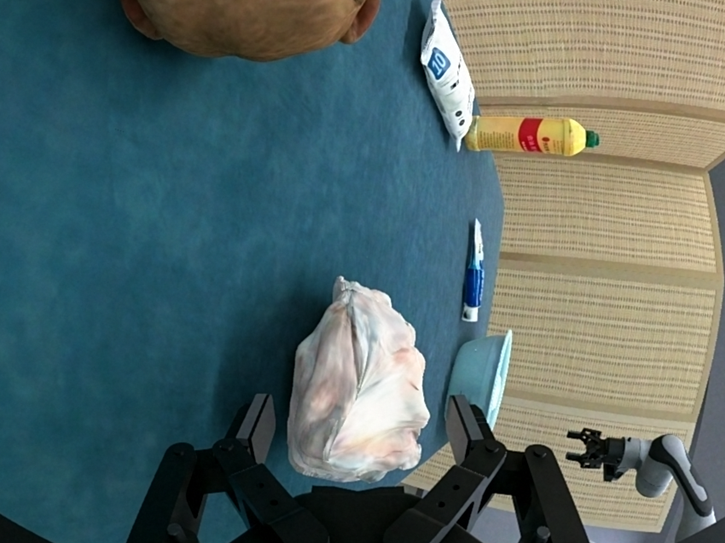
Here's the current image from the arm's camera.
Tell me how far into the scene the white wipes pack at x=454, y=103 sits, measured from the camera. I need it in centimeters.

42.1cm

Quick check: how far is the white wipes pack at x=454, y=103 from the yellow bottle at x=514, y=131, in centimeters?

18.2cm

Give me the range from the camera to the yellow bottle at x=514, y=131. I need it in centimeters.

54.3cm

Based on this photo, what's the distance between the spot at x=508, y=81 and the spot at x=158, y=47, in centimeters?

115.8cm

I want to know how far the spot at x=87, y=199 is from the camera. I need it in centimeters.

11.4cm

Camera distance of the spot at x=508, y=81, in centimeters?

101.2cm

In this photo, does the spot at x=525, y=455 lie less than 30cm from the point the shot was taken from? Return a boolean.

true

